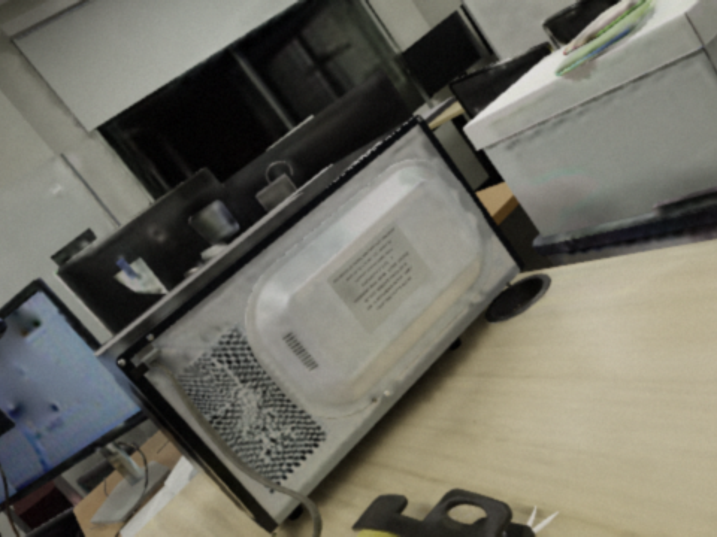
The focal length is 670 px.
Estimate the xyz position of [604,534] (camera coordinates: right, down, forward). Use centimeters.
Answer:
(15.9, 17.2, 42.9)

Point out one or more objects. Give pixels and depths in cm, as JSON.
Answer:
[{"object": "black round fixture", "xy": [529, 284], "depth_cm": 86.2}]

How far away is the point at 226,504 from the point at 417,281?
0.406m

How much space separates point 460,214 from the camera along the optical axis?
79.5 cm

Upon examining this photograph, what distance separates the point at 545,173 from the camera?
1.034 meters

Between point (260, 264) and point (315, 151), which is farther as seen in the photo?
point (315, 151)

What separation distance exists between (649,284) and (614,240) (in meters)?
0.350

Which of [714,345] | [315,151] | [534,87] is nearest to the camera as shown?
[714,345]

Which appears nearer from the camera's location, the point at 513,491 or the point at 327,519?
the point at 513,491

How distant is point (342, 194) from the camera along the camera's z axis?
0.751 m

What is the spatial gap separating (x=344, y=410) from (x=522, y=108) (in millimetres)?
524

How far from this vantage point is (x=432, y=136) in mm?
808

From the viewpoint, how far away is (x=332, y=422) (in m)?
0.723

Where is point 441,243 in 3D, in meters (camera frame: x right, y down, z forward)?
(0.094, -0.028, 0.762)

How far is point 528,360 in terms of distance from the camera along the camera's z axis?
687 mm

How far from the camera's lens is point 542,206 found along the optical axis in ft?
3.562

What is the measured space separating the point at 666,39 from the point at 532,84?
0.865 ft

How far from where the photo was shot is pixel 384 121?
1.647m
